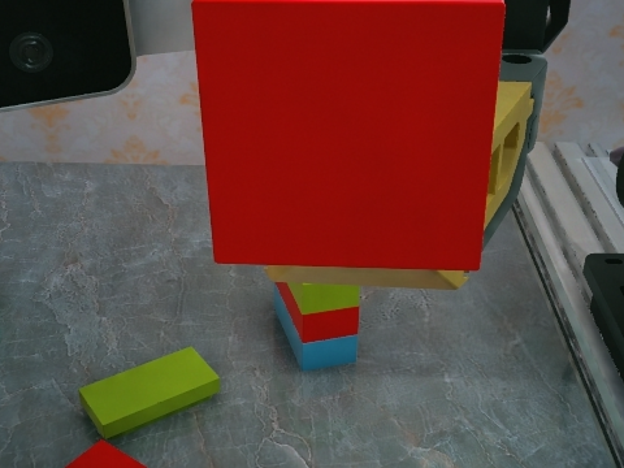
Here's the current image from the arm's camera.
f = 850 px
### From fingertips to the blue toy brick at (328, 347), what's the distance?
39.0 cm.

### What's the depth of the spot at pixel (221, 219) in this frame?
9.8 cm.

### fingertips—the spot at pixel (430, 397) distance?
38.7 cm.

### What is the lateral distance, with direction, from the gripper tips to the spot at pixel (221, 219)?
0.9 cm to the left.

